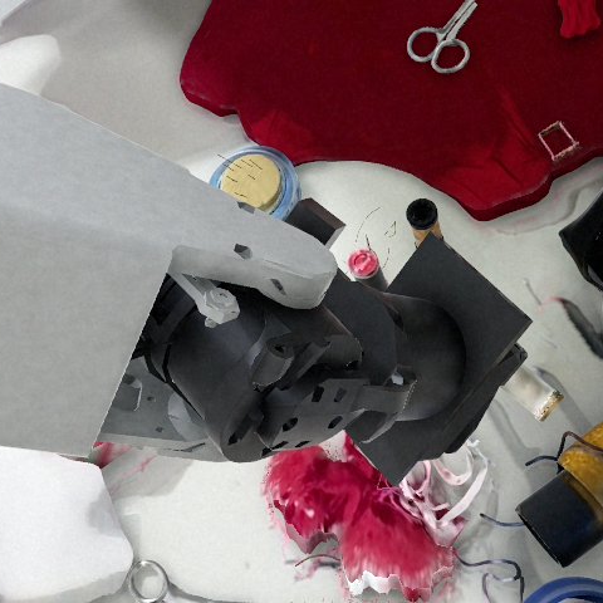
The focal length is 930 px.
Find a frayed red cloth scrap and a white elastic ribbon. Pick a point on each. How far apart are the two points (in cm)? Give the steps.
Frayed red cloth scrap: pixel (385, 558), depth ≈ 55.0 cm
White elastic ribbon: pixel (461, 508), depth ≈ 55.5 cm
Offset across the image ≈ 5.4 cm
Depth offset = 55.5 − 55.0 = 0.5 cm
Straight-line distance = √(offset across the image² + depth offset²) = √(5.4² + 0.5²) = 5.4 cm
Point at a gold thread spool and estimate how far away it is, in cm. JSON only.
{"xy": [554, 515], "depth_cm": 51.2}
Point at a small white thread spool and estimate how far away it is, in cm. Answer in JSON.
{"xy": [537, 402], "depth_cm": 49.9}
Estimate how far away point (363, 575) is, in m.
0.553
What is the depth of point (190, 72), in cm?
68.7
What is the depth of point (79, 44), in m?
0.728
